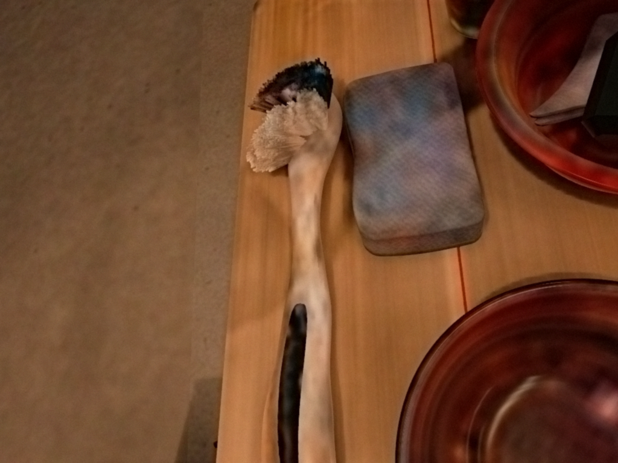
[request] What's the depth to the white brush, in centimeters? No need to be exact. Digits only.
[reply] 24
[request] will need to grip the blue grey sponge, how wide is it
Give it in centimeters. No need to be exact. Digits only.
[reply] 7
